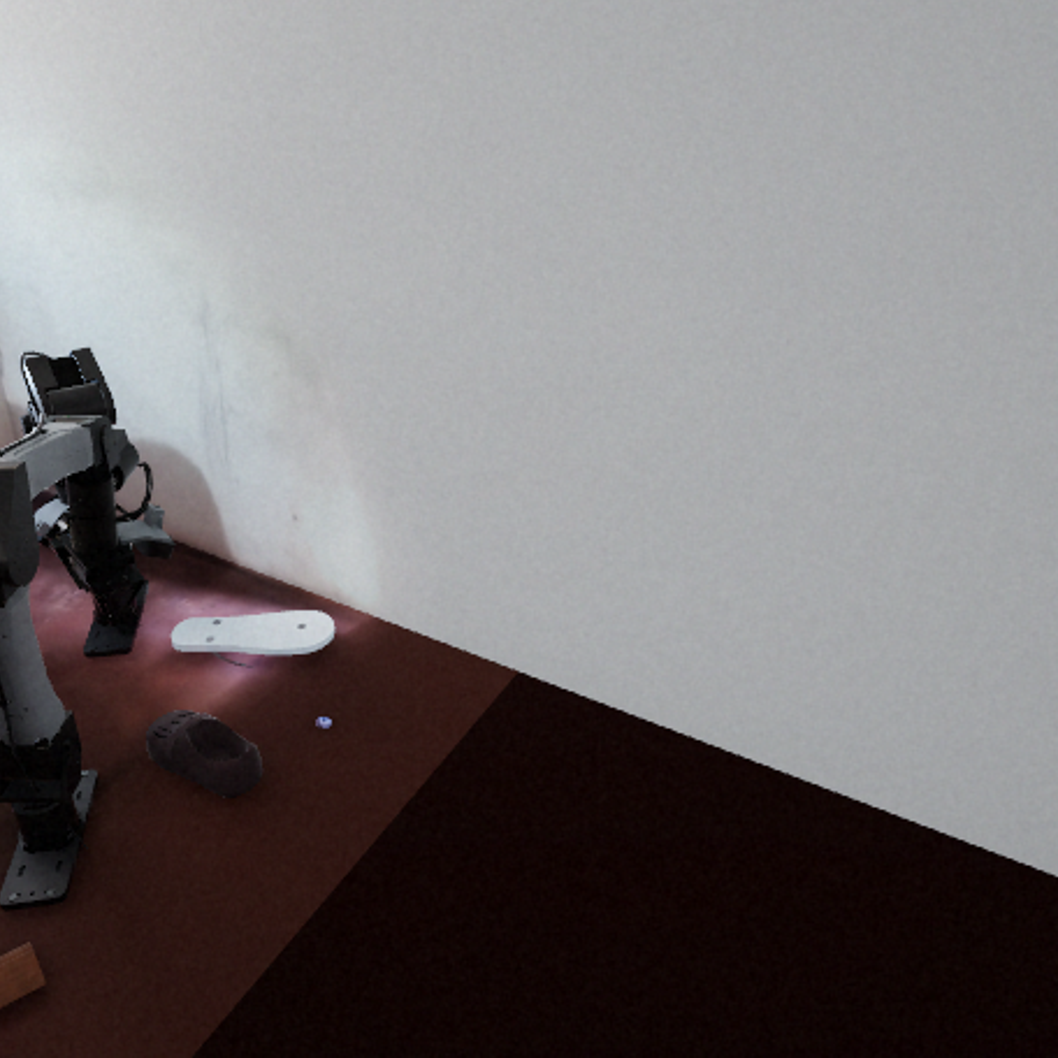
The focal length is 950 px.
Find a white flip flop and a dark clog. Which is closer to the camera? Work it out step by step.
White flip flop: at (298, 636), depth ≈ 144.1 cm
Dark clog: at (184, 732), depth ≈ 121.4 cm
Depths: 121.4 < 144.1
Closer: dark clog
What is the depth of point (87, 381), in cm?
133.2
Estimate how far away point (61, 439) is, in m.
1.093
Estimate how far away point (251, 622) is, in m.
1.473
